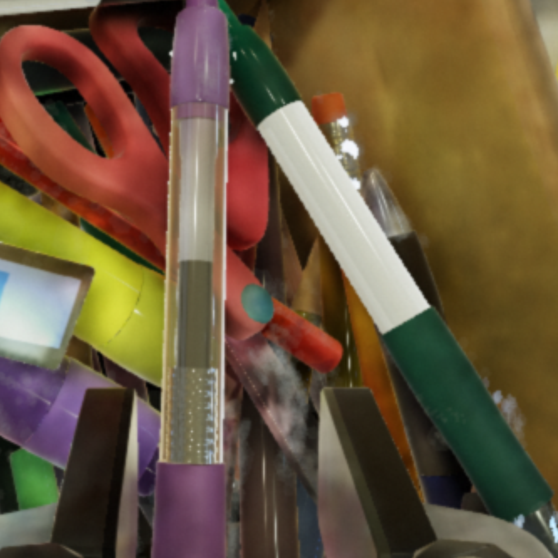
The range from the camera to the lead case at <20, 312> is 6 in.
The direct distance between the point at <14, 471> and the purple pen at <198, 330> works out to 2 in.
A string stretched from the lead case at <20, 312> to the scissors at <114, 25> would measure 2 in.
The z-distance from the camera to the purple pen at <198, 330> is 6 in.
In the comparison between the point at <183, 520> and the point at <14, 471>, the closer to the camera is the point at <183, 520>.
